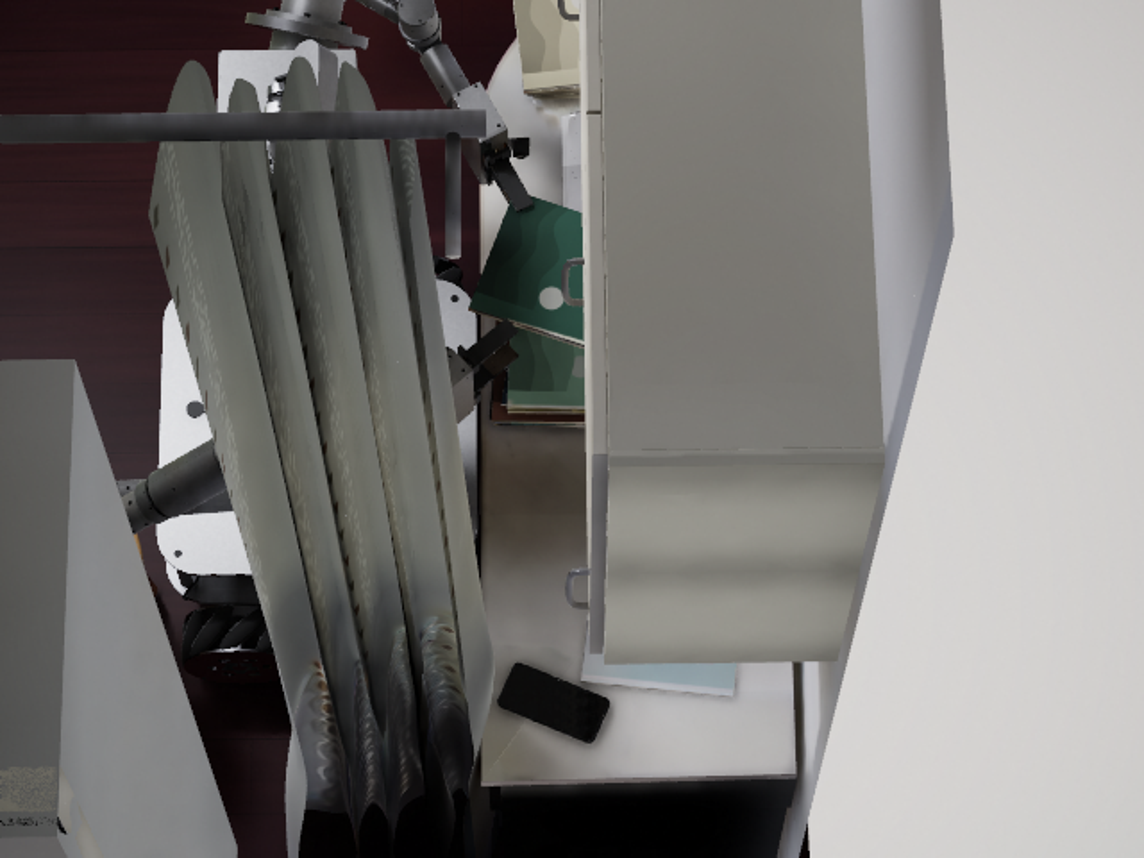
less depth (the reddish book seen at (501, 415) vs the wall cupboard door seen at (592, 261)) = wall cupboard door
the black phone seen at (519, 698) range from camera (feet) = 17
